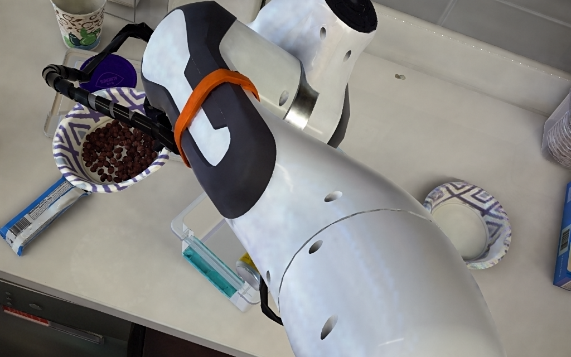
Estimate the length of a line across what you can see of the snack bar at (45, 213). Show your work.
Actual size ≈ 4.1 cm
Edges: (34, 200), (53, 222)
Size in pixels = √((53 − 34)² + (222 − 200)²) = 29 px
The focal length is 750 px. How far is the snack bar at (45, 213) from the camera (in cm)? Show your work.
Depth = focal length × actual size / size in pixels = 750 × 4.1 / 29 = 106.0 cm
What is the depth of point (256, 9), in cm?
119.0
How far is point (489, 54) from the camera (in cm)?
126.3
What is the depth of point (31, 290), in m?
1.081
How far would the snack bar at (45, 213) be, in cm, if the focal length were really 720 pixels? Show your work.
Depth = focal length × actual size / size in pixels = 720 × 4.1 / 29 = 101.8 cm
